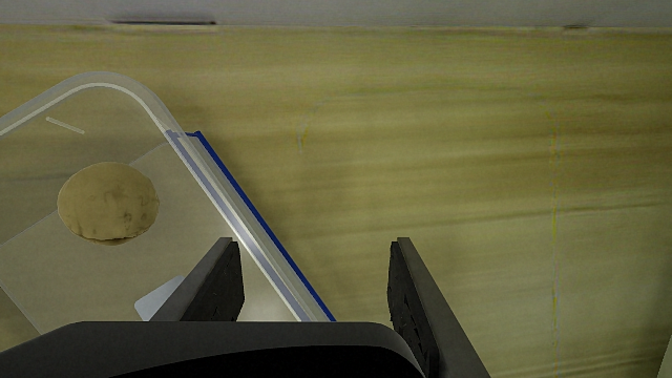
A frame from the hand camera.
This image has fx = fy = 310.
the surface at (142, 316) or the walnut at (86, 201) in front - the walnut at (86, 201)
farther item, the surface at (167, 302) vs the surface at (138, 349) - the surface at (167, 302)
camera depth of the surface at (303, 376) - 2 centimeters
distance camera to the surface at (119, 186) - 14 centimeters
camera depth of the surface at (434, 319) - 7 centimeters
